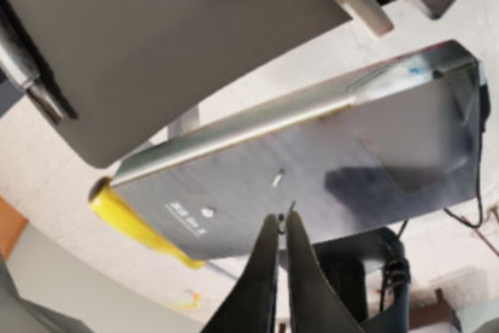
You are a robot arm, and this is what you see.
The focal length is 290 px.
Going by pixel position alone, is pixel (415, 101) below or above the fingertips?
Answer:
above
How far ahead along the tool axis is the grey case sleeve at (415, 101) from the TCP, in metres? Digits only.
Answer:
0.033
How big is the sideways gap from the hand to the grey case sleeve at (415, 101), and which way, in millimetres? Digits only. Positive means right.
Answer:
+55
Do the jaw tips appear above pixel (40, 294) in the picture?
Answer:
yes
